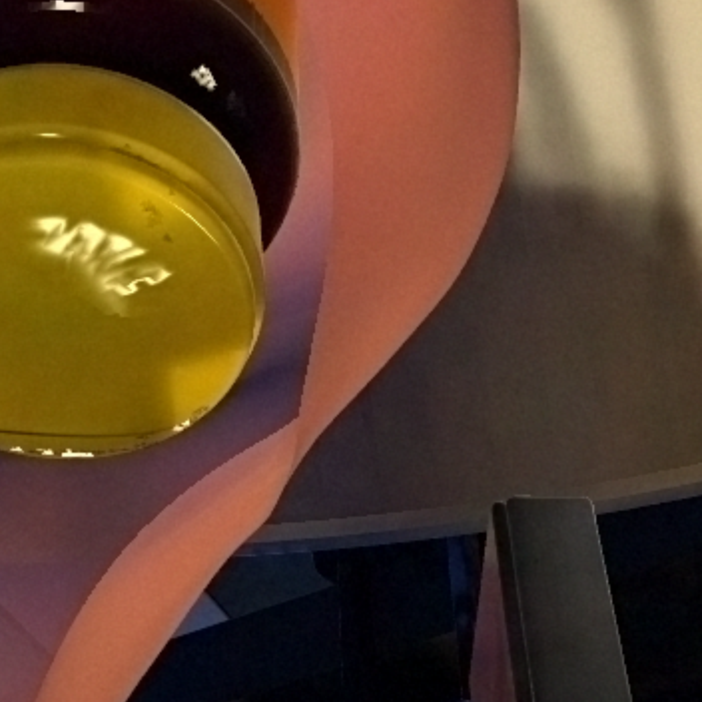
> Tell me how far into the scene the surface at (6, 0) sits, measured from the camera. I need it in centimetres. Leave out the unit.
17.6
> Tell me how far into the scene the surface at (601, 102) sits, measured from the camera. I need it in centimetres. Leave out the unit.
29.1
> Tell me how far into the scene the surface at (561, 138) sits, measured from the camera. I need it in centimetres. Leave out the unit.
29.6
> Tell me how far into the scene the surface at (258, 150) sits, measured from the camera. I need it in centimetres. Leave out the unit.
18.8
> Tell me how far into the scene the surface at (657, 361) sits, measured from the camera. I need it in centimetres. Leave out the unit.
33.0
> Tell me how far into the scene the surface at (198, 150) sits, measured from the camera. I need it in centimetres. Leave out the unit.
16.9
